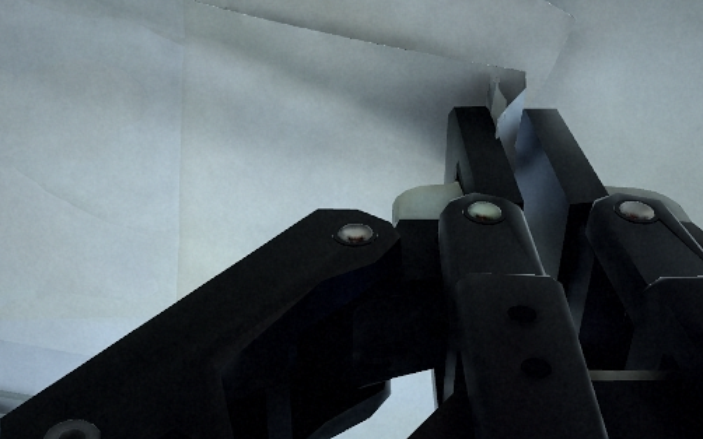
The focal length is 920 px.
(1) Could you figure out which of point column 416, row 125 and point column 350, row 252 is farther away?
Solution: I'd go with point column 416, row 125.
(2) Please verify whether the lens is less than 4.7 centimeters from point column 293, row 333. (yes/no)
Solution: no
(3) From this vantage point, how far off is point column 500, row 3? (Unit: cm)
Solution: It's 16.7 centimeters away.
